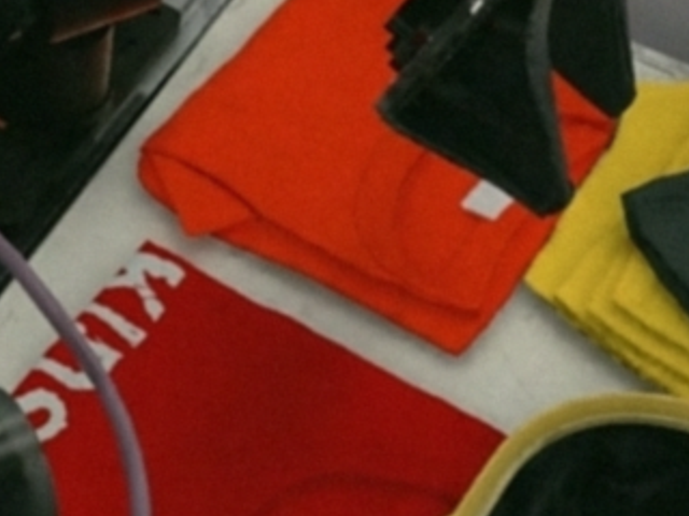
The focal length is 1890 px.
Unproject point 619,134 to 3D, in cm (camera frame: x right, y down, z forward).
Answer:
(15.7, -7.1, 109.1)

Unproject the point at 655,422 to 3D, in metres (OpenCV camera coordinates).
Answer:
(0.136, 0.072, 0.833)

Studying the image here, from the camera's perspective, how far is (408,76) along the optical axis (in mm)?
702

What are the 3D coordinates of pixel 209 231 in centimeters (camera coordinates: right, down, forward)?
(-7.1, -1.4, 99.5)

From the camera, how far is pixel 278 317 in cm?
94.9

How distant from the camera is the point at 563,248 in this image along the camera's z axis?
1039 millimetres

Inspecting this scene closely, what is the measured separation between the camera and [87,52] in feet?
3.239

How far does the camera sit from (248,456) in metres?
0.906

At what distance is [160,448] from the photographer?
35.42 inches

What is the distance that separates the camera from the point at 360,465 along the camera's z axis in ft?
2.999

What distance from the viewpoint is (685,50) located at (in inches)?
48.03

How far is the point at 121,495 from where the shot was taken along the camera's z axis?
87.8 cm
